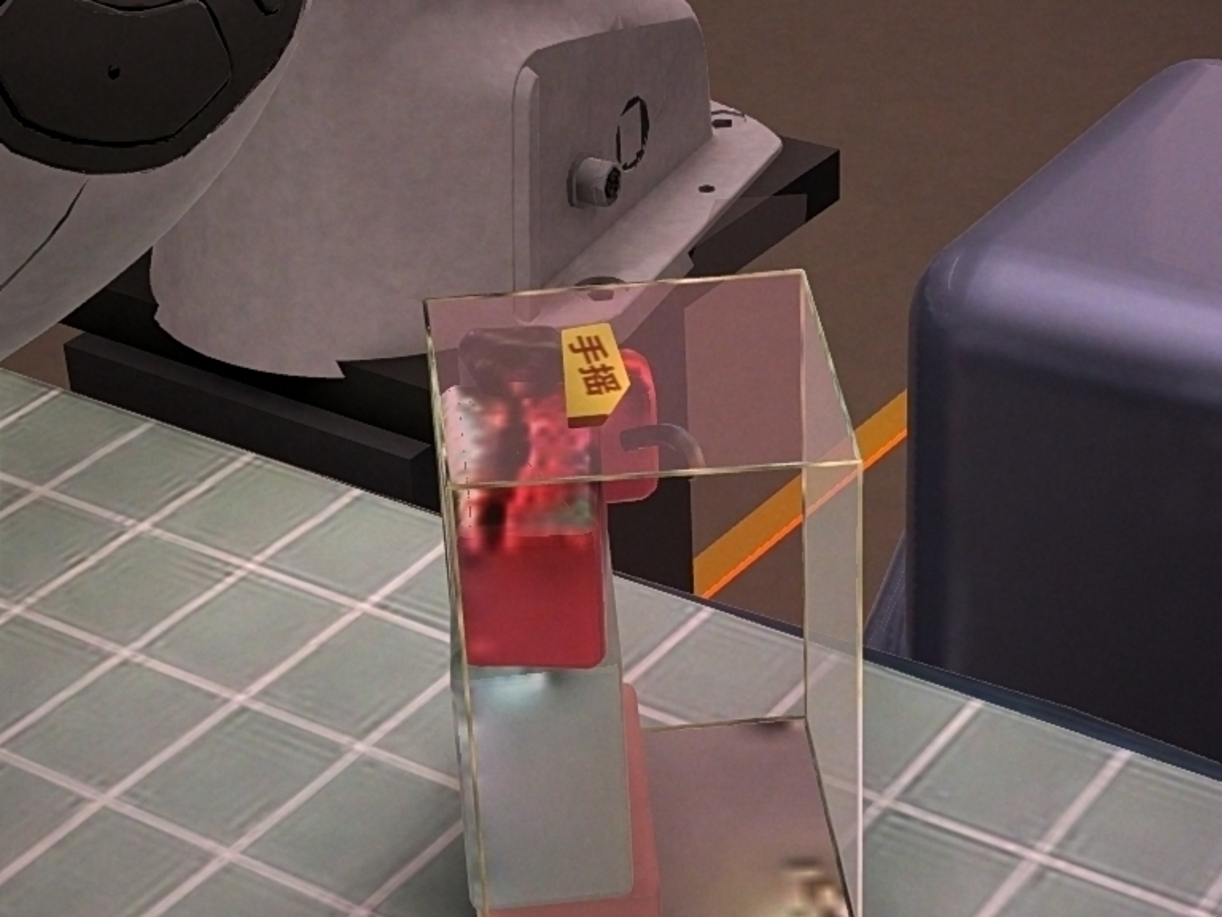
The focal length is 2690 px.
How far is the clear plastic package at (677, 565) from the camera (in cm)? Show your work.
Actual size ≈ 8.1 cm
Edge pixels: (447, 583), (862, 552)
Size in pixels = √((862 − 447)² + (583 − 552)²) = 416 px
Depth = focal length × actual size ÷ size in pixels = 2690 × 8.1 ÷ 416 = 52.4 cm
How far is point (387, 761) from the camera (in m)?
0.641
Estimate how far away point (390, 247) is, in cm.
77.5
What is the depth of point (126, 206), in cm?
33.8
